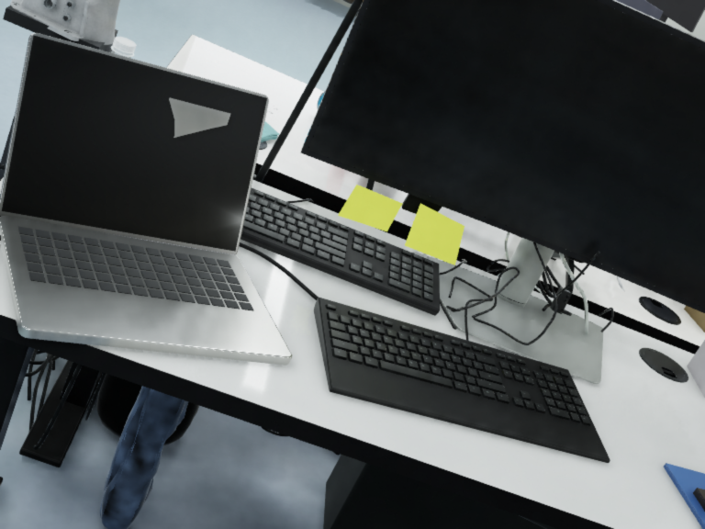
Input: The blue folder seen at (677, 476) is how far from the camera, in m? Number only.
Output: 1.27
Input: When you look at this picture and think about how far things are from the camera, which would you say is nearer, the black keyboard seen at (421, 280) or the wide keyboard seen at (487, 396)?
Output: wide keyboard
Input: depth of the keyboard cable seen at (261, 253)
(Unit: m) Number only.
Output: 1.32
